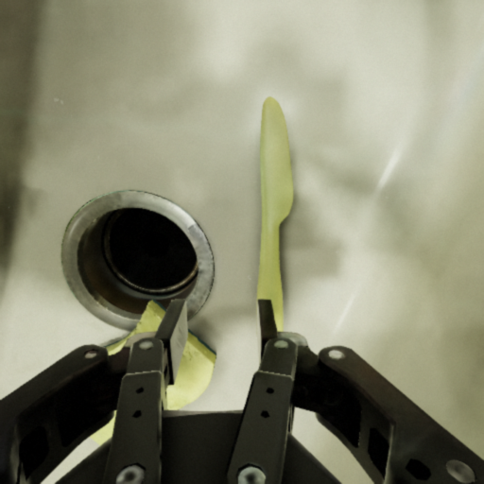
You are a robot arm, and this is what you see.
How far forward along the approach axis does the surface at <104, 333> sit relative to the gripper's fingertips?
0.087 m or so.
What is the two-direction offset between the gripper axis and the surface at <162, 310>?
The gripper should go 0.049 m left and 0.036 m down.
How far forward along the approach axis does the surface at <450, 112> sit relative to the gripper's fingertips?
About 0.060 m.
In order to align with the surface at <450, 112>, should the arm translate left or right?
Pretty sure it's right.
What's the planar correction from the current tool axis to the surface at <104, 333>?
Jog 0.099 m left and 0.060 m down.
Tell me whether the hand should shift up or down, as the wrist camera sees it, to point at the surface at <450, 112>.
Up, as the camera sees it.
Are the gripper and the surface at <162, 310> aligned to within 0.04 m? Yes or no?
no
